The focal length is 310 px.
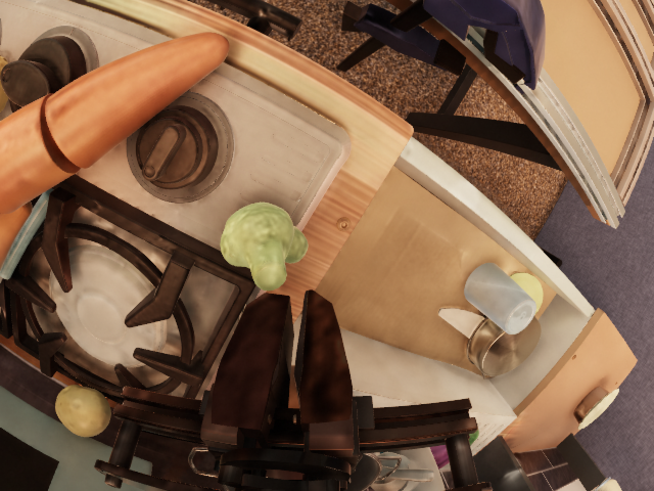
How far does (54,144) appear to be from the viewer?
7.5 centimetres

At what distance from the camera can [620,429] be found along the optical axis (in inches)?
13.86

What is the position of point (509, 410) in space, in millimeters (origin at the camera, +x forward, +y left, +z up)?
(293, -223, -201)

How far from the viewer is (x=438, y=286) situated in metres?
0.282

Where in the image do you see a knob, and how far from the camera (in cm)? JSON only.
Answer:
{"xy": [178, 158], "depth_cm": 10.4}

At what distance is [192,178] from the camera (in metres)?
0.112

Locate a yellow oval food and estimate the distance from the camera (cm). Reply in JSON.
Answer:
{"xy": [91, 406], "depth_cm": 12.5}

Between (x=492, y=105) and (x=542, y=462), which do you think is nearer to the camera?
(x=542, y=462)

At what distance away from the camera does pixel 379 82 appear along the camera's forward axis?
23.96 inches

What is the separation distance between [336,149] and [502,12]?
8.9cm

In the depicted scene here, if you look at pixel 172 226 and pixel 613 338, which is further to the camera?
pixel 613 338

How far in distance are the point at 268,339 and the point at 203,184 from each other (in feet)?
0.245

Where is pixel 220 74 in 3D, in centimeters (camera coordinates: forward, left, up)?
(10.7, 4.3, 7.0)

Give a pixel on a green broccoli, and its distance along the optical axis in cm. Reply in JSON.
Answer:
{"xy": [264, 247], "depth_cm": 10.5}

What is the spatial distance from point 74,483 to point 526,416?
1.493 feet

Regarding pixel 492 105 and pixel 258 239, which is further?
pixel 492 105

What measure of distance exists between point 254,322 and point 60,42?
14.2 centimetres

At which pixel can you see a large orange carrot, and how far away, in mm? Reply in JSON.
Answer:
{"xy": [38, 165], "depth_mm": 70}

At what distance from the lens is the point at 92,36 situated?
86 mm

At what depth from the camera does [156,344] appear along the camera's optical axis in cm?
14.5

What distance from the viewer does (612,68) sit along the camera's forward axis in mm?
147

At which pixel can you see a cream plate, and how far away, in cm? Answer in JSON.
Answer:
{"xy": [589, 417], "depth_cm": 32.8}
